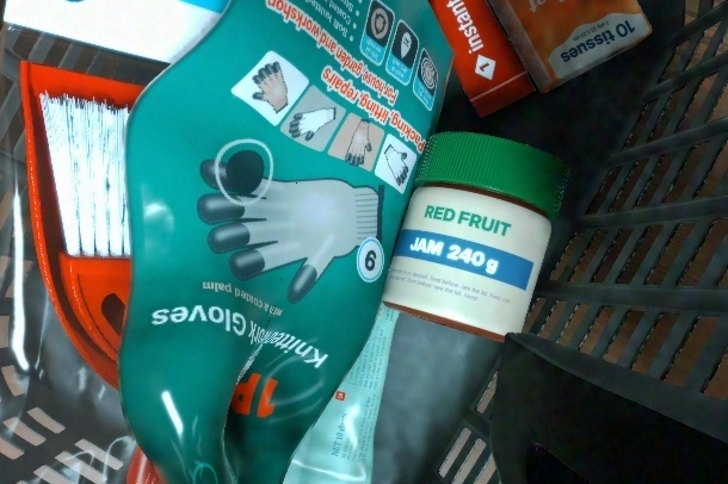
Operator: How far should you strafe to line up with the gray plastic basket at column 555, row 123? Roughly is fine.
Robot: Right by 0.16 m
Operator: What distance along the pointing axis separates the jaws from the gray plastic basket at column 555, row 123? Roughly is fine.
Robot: Approximately 0.30 m
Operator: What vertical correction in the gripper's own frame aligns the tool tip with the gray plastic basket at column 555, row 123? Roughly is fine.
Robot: Down by 0.05 m
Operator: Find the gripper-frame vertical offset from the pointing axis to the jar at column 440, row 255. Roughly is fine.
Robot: Down by 0.08 m
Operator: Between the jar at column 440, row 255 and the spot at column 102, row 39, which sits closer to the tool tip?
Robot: The spot at column 102, row 39
